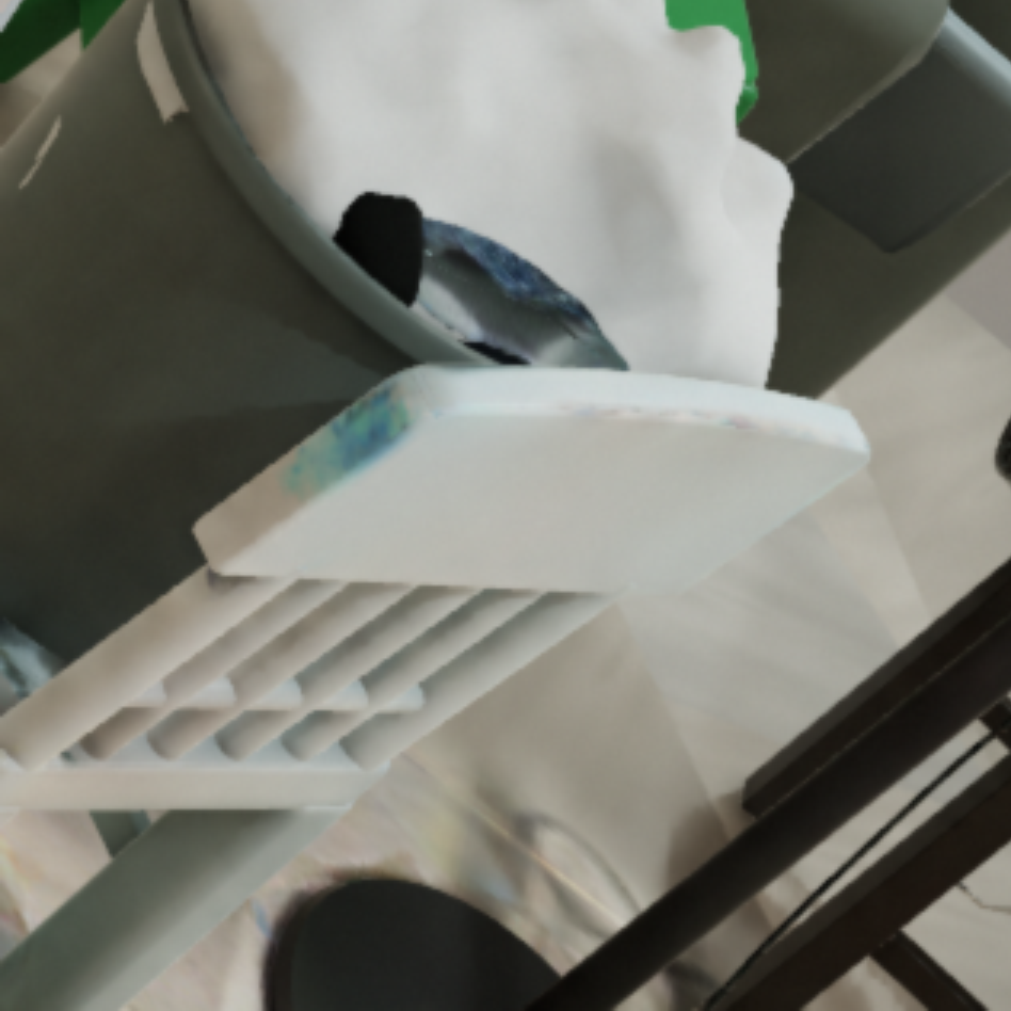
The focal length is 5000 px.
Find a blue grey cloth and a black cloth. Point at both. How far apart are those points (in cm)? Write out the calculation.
Blue grey cloth: at (484, 295), depth ≈ 243.6 cm
Black cloth: at (366, 225), depth ≈ 239.2 cm
Offset across the image ≈ 6.4 cm
Depth offset = 243.6 - 239.2 = 4.4 cm
Straight-line distance = √(offset across the image² + depth offset²) = √(6.4² + 4.4²) = 7.8 cm
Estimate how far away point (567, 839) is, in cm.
334.9
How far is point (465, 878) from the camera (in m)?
3.234
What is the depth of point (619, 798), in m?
3.429
